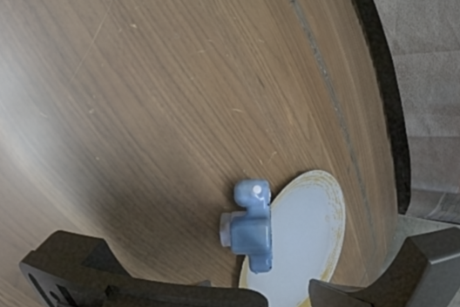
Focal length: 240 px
measured fingertip distance to the surface at (261, 40): 24.2 cm
EE-frame delta to the surface at (99, 30): left: 11.7 cm, then up: 17.0 cm, then forward: 4.9 cm
